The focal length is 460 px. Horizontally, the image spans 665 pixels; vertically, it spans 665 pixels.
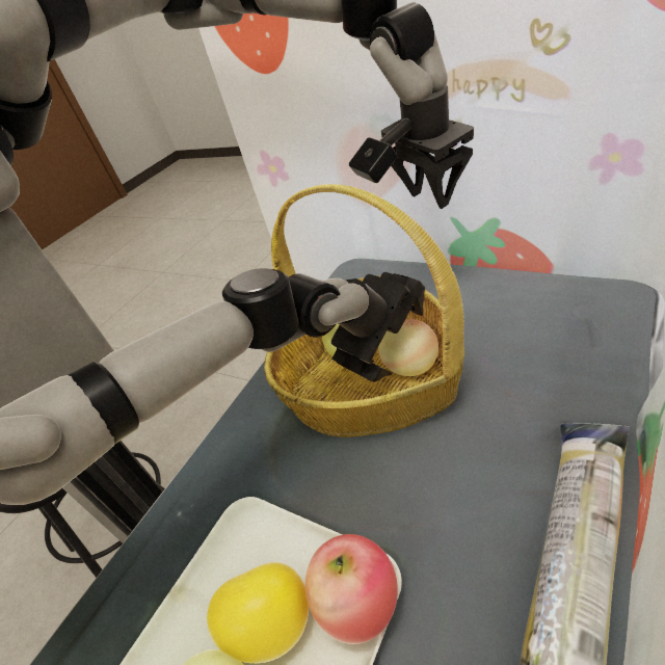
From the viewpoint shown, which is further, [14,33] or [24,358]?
[24,358]

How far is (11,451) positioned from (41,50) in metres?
0.393

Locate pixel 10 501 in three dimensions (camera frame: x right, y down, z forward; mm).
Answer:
(-214, 112, 309)

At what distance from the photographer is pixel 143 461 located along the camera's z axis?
5.383 ft

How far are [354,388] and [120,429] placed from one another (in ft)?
1.182

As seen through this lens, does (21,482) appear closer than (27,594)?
Yes

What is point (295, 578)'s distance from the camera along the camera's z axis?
0.429 m

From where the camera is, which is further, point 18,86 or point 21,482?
point 18,86

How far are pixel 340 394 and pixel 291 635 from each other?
12.15 inches

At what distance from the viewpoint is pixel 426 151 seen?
54.9 cm

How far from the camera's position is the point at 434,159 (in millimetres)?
546

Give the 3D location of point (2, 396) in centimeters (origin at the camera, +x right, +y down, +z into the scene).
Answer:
(-37.6, 7.3, 53.0)

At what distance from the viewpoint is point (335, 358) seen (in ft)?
1.954

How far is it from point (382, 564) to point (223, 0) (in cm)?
68.6

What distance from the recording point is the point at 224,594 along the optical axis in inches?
16.22

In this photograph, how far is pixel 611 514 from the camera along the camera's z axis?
41.7 centimetres

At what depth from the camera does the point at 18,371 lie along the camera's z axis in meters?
0.540

